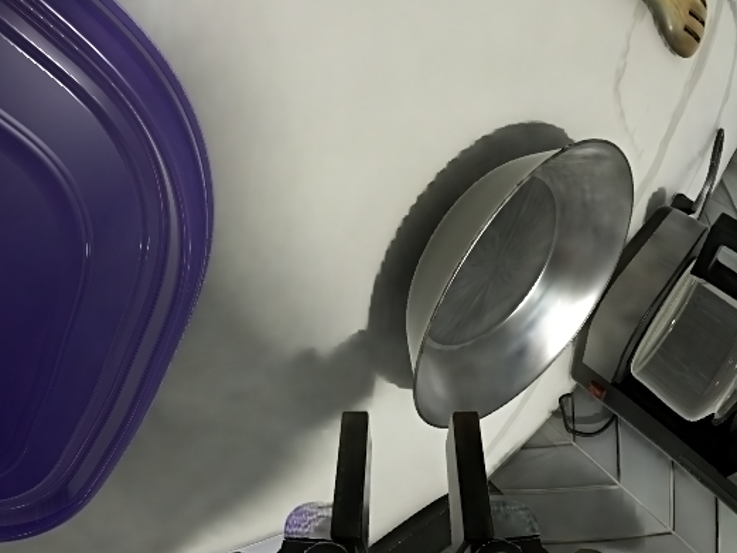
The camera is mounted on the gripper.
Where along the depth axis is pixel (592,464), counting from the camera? 13.7 inches
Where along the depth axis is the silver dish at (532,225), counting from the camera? 6.7 inches
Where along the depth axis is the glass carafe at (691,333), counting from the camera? 8.7 inches
